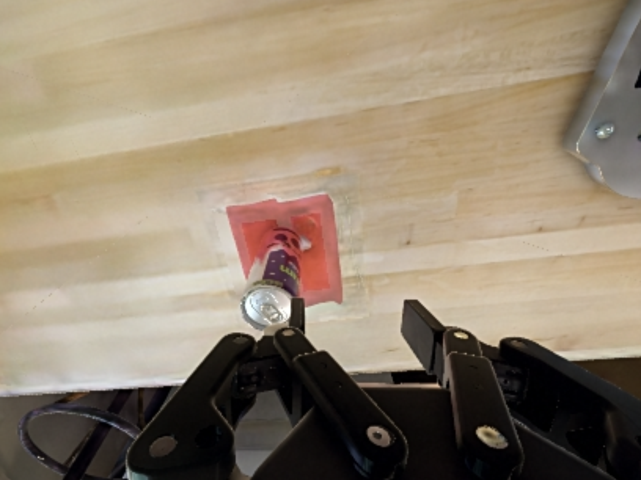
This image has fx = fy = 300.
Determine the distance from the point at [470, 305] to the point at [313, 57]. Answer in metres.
0.367 meters
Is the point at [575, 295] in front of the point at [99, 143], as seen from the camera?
no
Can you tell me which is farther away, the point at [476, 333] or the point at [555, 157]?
The point at [476, 333], I'd say.
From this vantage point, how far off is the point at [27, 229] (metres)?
That's 0.359 meters.
